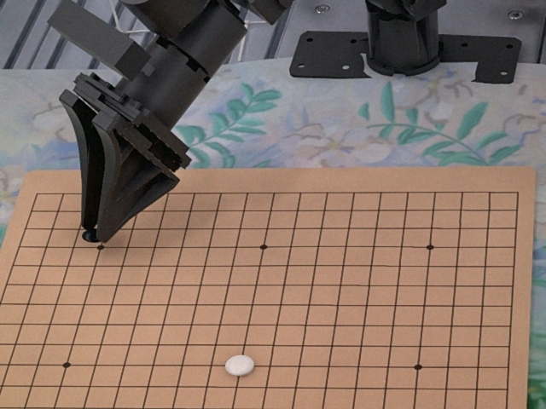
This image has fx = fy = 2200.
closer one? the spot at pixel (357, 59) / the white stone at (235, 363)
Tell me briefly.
The white stone at (235, 363) is the nearer one.

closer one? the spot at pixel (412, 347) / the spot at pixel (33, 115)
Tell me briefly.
The spot at pixel (412, 347) is the nearer one.

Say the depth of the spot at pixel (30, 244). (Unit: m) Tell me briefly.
The depth is 1.81 m.

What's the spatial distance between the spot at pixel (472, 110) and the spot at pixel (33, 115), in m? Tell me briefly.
Estimated: 0.39 m.

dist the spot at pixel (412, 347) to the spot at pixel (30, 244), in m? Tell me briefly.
0.35 m or so.

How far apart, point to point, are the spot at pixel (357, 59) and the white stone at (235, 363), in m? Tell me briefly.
~0.39 m

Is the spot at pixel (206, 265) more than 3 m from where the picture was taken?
no

